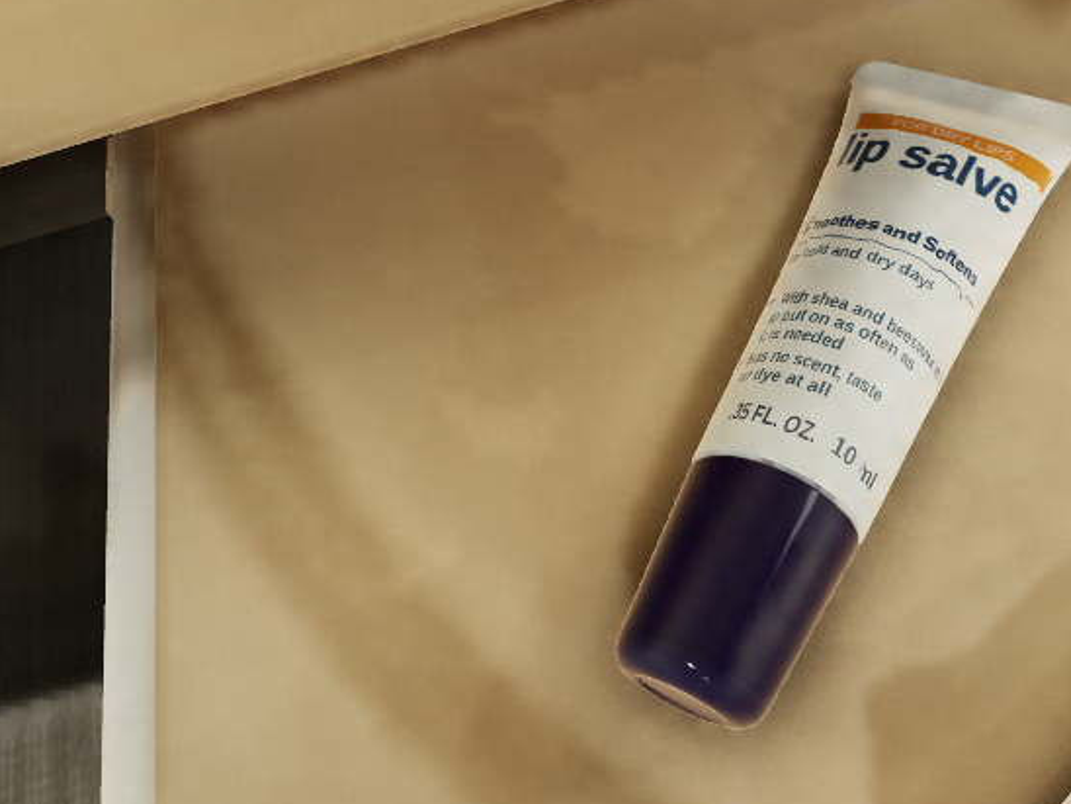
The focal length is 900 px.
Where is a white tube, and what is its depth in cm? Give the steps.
Pixel: (898, 161)
Endpoints: (795, 240), (972, 327)
Apparent span = sqrt((972 - 795)^2 + (327 - 240)^2) = 197 px
Actual span ≈ 2.1 cm
Distance from the camera = focal length * actual span / apparent span = 900 * 2.1 / 197 = 9.6 cm
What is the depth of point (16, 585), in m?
0.894
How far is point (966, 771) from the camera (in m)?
0.089
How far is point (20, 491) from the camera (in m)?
0.933
